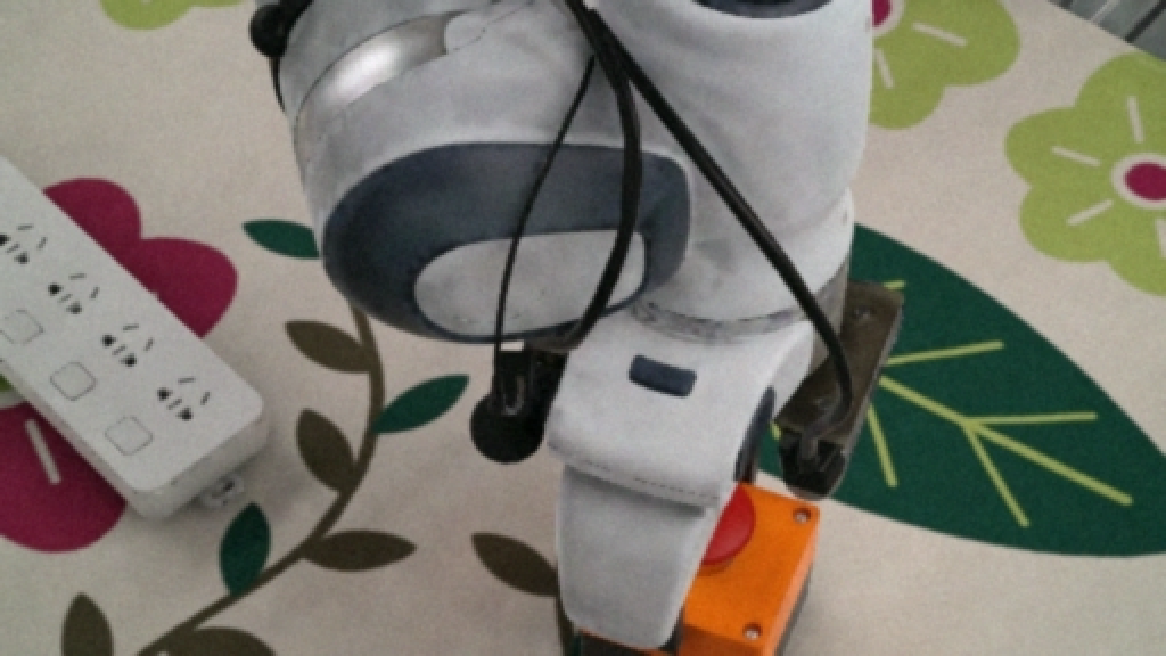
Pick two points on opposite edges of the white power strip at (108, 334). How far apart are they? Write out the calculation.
True span: about 7.4 cm
Edge pixels: (36, 407), (149, 294)
Apparent span = sqrt((149 - 36)^2 + (407 - 294)^2) = 160 px
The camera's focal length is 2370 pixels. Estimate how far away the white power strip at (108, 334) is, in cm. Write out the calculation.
Depth = focal length * true span / apparent span = 2370 * 7.4 / 160 = 109.6 cm
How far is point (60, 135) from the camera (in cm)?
119.1
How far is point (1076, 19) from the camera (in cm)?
120.0
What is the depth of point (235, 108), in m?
1.200
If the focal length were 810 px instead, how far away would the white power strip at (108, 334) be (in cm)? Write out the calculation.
Depth = focal length * true span / apparent span = 810 * 7.4 / 160 = 37.5 cm
